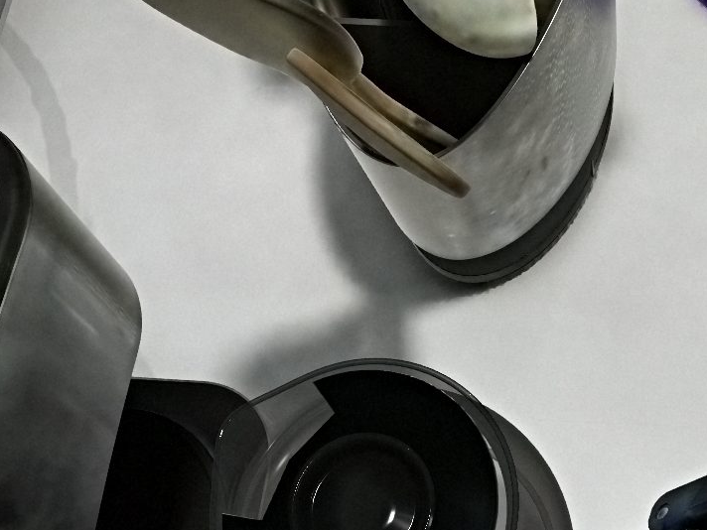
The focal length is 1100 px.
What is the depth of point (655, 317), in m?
0.498
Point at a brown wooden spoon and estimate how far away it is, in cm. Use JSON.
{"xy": [404, 150], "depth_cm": 24.0}
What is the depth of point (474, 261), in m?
0.489
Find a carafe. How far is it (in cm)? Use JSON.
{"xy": [371, 472], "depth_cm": 35.2}
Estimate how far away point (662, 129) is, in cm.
53.4
